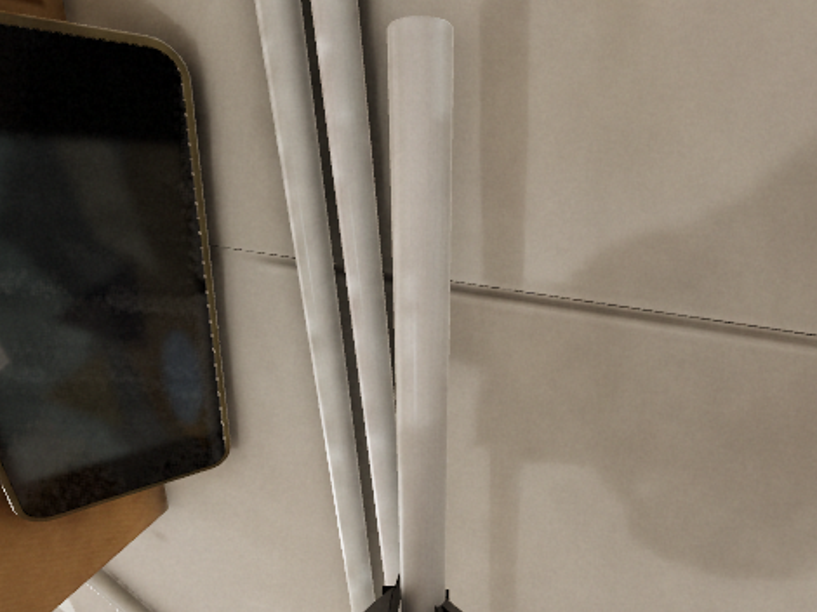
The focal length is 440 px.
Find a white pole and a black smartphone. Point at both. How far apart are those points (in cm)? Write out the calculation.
White pole: pixel (425, 296), depth ~ 8.8 cm
Black smartphone: pixel (103, 315), depth ~ 15.3 cm
Difference in the image plane ~ 11.2 cm
Depth difference = 15.3 - 8.8 = 6.5 cm
Total distance = sqrt(difference in the image plane**2 + depth difference**2) = sqrt(11.2**2 + 6.5**2) = 12.9 cm
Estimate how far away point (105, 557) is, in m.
0.225
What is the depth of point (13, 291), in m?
0.136
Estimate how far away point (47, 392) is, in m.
0.154
